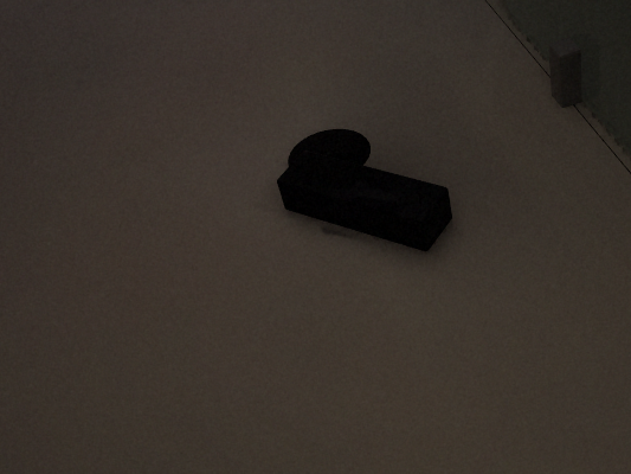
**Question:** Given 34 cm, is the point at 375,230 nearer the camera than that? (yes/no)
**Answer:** No.

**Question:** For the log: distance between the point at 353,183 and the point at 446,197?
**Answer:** 6.9 cm.

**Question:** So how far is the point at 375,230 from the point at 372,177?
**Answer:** 3.9 cm.

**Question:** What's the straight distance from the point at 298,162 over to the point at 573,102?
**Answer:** 22.2 cm.

